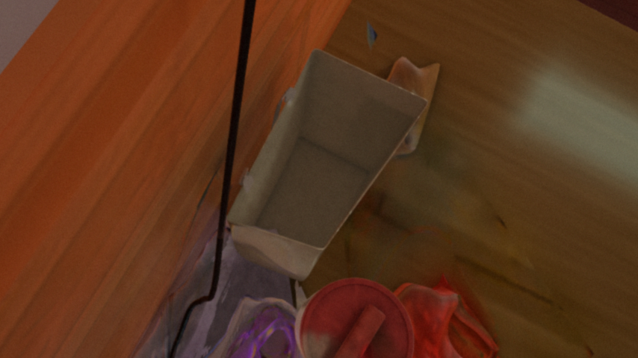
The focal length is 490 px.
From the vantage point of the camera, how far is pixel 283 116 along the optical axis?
0.493m

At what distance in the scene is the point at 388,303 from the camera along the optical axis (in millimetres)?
432

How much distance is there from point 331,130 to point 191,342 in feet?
1.018

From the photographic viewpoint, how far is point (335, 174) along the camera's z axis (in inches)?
27.34

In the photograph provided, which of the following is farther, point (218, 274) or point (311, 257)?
point (311, 257)

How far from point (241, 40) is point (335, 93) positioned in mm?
298

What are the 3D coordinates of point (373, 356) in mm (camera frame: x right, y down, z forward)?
(47, 154, 419)

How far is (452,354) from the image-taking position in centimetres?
61.6

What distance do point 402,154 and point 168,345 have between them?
1.321ft

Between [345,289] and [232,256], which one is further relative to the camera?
[232,256]

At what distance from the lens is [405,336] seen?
426 millimetres

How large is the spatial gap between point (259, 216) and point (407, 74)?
292 millimetres

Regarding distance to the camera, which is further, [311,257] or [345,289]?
[311,257]

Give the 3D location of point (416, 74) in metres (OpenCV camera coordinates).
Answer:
(0.141, -0.152, 0.707)

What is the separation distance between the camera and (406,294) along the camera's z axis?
62.3 cm

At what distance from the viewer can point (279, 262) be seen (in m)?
0.566

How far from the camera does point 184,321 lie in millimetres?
481
